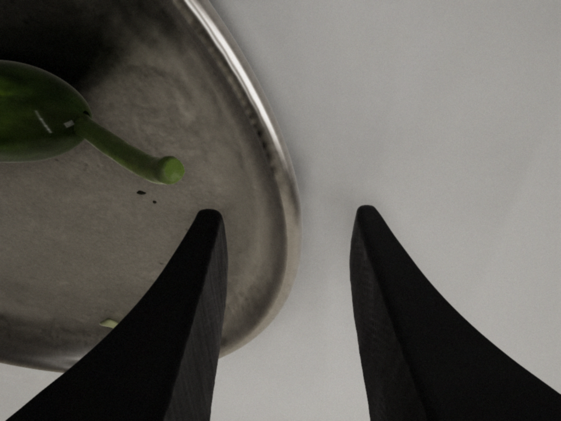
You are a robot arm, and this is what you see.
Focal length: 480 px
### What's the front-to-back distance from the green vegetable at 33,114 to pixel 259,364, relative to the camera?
Approx. 143 mm

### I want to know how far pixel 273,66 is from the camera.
Approx. 116 mm

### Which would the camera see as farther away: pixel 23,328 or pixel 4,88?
Pixel 23,328

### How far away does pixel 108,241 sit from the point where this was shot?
Approx. 179 mm

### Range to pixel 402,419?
Approx. 82 mm

